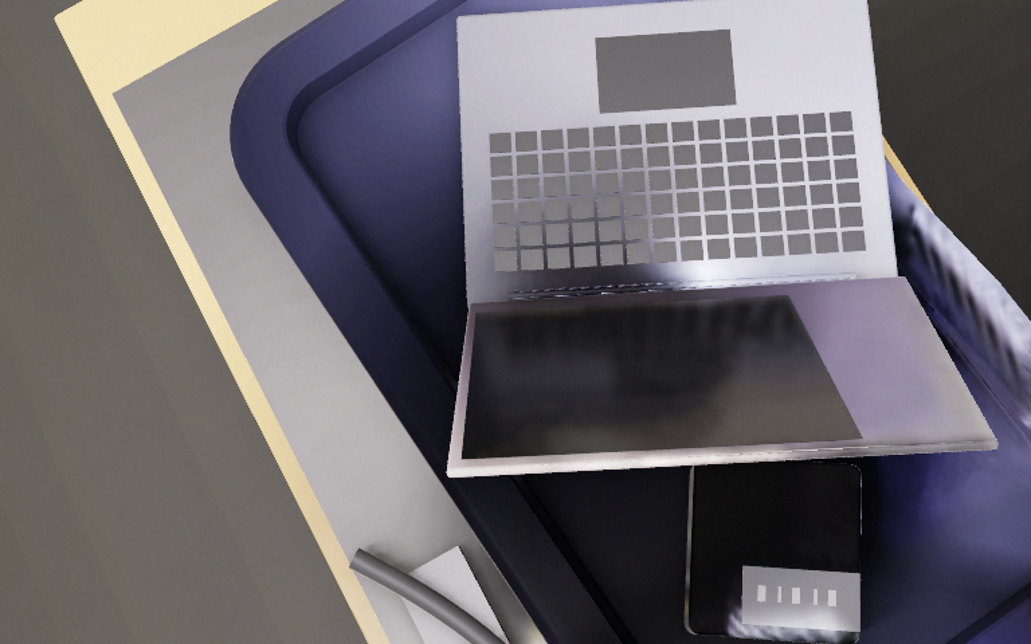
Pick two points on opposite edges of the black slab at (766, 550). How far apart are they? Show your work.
True size ≈ 11.2 cm
Endpoints: (687, 550), (860, 552)
Size in pixels = sqrt((860 - 687)^2 + (552 - 550)^2) = 173 px
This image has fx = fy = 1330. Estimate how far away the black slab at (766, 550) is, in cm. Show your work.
Depth = focal length * true size / size in pixels = 1330 * 11.2 / 173 = 86.1 cm
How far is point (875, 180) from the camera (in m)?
0.953
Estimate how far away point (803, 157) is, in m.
0.960
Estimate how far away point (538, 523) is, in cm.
90.7
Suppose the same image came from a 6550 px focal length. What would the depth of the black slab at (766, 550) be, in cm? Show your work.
Depth = focal length * true size / size in pixels = 6550 * 11.2 / 173 = 424.0 cm
